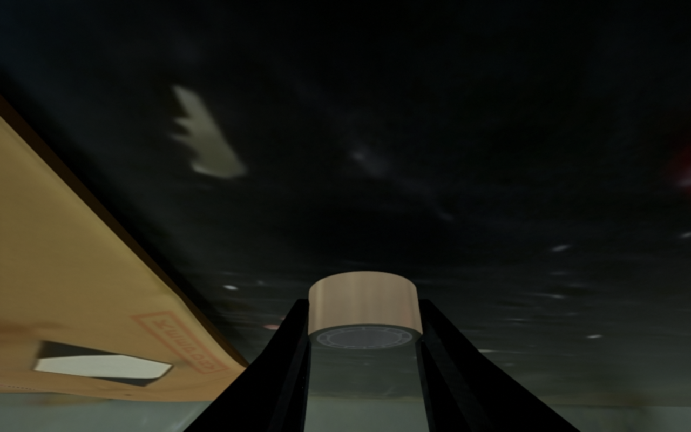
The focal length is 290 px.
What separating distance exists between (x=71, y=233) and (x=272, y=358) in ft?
0.454

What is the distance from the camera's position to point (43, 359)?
0.846 ft

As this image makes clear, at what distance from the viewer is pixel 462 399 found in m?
0.068

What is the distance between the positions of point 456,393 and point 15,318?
0.284 m

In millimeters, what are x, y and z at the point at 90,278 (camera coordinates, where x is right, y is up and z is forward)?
(-152, -37, 172)

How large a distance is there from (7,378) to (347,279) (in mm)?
433

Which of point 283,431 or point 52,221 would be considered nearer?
point 283,431

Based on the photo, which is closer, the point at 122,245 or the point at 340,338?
the point at 340,338

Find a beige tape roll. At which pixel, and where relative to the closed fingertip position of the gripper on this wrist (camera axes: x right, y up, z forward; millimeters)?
(356, 299), offset (-3, 10, -21)

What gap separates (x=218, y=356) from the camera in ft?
0.928

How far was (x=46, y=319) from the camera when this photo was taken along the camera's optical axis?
0.660 ft

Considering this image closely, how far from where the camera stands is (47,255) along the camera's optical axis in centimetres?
15.3

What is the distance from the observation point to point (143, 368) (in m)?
0.281

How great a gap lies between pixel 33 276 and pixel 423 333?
0.217 metres

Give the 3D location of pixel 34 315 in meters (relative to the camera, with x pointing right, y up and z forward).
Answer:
(-0.211, -0.067, 0.195)

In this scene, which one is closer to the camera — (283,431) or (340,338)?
(283,431)

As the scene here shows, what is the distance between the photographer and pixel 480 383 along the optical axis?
66 millimetres

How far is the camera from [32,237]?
0.143 metres
